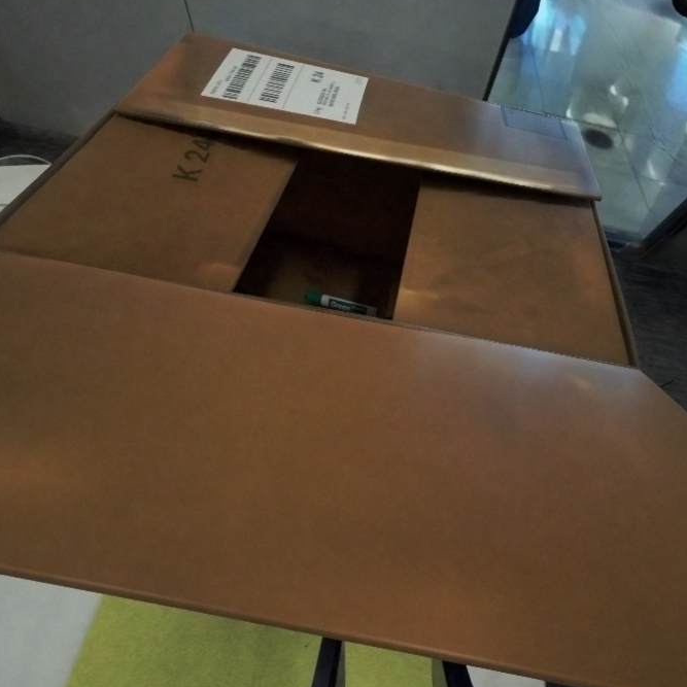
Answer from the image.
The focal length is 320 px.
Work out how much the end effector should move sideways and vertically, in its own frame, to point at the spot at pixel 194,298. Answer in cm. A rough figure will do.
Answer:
Left 12 centimeters, up 14 centimeters.
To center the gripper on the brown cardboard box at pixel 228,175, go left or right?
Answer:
Left.
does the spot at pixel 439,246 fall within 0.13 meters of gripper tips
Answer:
No.
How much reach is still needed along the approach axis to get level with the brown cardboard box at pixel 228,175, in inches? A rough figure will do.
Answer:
Approximately 7 inches.
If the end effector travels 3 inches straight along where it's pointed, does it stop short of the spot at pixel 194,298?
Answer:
Yes.
